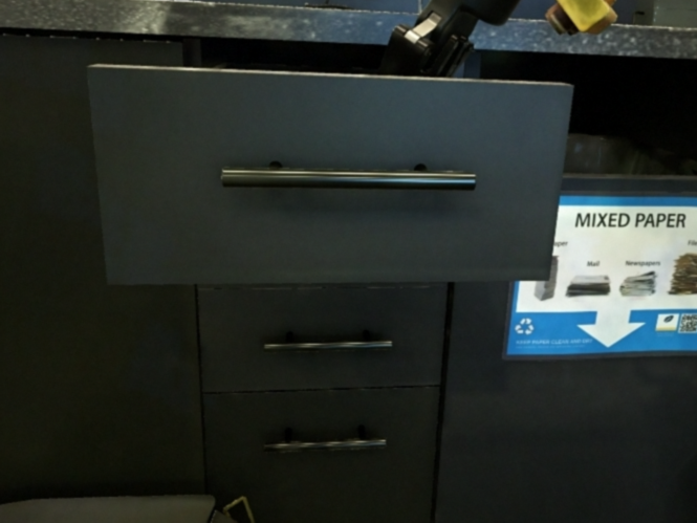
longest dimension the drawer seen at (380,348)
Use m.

About 0.304 m.

